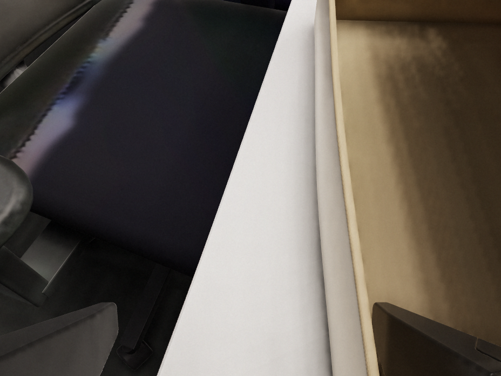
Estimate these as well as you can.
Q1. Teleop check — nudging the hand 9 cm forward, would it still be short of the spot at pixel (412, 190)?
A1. No.

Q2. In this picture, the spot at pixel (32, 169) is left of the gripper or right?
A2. The answer is left.

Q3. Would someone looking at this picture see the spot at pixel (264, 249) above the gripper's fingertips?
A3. Yes.

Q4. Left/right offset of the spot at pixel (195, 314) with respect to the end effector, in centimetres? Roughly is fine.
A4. I'd say 2 cm to the left.

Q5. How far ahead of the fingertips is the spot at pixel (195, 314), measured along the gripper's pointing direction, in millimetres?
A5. 18 mm or so.

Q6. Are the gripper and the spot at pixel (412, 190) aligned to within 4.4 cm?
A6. No.

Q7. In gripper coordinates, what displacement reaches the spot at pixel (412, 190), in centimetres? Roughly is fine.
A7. Move the gripper 7 cm to the right, 3 cm up and 5 cm forward.

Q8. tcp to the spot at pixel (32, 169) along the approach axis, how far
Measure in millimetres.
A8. That'd be 328 mm.

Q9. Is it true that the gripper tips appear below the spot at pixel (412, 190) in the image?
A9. Yes.

